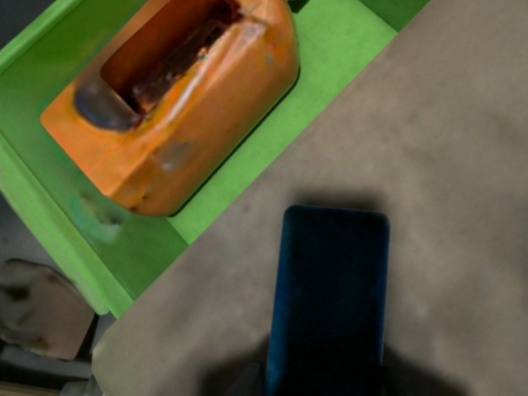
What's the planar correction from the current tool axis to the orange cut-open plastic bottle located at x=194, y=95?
8.5 cm to the left; 2.3 cm up.
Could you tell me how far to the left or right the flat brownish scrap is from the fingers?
22.6 cm to the left.
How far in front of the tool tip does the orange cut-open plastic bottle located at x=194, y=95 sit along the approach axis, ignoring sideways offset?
20.6 cm.
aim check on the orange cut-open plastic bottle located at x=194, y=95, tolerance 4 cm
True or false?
False.
